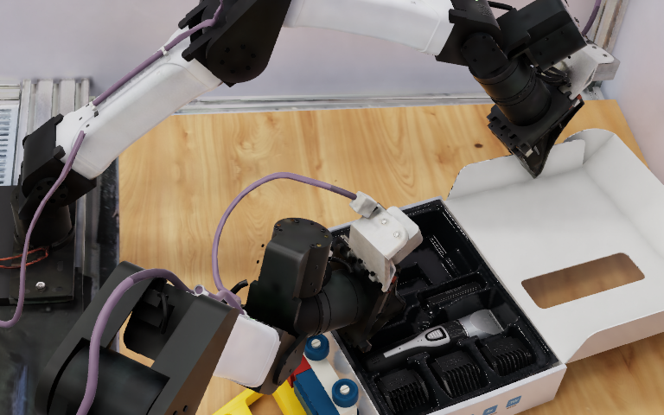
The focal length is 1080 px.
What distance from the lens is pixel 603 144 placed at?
1.373 metres

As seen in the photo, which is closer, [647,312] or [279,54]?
[647,312]

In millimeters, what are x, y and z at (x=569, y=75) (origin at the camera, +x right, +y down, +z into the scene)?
(274, -152, 1244)

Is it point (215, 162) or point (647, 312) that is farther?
point (215, 162)

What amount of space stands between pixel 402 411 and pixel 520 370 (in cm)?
13.5

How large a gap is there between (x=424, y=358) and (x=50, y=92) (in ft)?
2.194

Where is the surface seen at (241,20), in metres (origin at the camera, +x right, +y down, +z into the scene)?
(-0.087, -0.181, 1.043)

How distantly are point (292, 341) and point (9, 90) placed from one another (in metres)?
0.697

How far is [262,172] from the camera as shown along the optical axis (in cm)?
140.0

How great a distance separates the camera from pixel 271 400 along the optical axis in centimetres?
115.4

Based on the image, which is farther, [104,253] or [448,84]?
[448,84]

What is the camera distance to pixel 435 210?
1.294 meters

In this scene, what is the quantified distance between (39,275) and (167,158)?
0.260 metres

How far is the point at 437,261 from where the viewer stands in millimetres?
1286

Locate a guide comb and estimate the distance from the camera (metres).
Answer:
(443, 366), 1.145 metres

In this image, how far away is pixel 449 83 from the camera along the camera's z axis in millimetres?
1604

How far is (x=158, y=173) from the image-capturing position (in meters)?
1.384

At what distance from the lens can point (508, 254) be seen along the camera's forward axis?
49.18 inches
